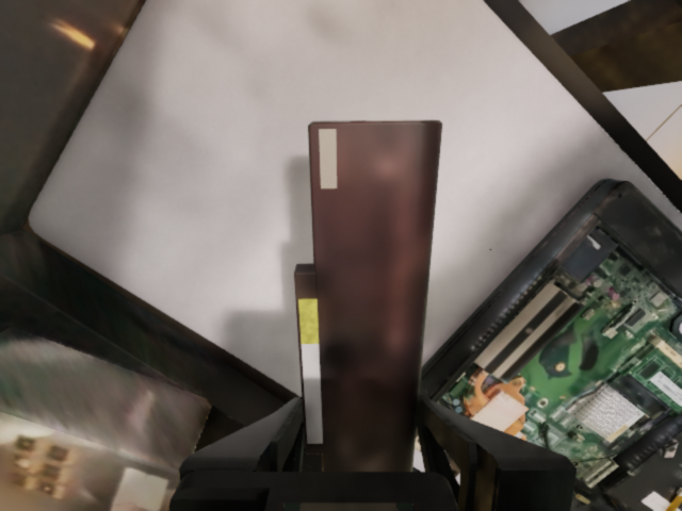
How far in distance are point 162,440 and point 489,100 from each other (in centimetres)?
28.0

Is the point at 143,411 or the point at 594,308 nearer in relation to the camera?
the point at 143,411

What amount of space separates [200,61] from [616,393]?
378mm

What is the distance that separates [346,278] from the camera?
13.5 cm

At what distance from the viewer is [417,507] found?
0.083m

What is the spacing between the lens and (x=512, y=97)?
23.0cm

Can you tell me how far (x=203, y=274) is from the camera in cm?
25.8

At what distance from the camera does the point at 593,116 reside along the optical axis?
23.9cm

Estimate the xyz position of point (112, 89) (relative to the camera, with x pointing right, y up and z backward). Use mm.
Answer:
(-137, 99, -218)

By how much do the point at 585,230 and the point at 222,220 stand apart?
238mm

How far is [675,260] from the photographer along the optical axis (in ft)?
0.806

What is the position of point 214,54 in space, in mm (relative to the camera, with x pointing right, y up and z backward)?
(-75, 119, -215)

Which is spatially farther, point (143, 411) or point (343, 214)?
point (143, 411)

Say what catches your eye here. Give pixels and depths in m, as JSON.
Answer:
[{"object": "dark long bar", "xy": [394, 185], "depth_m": 0.123}]

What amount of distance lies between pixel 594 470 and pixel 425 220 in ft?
1.066

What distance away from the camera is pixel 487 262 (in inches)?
10.45

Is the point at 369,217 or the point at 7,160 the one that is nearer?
the point at 369,217

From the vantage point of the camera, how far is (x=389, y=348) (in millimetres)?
147
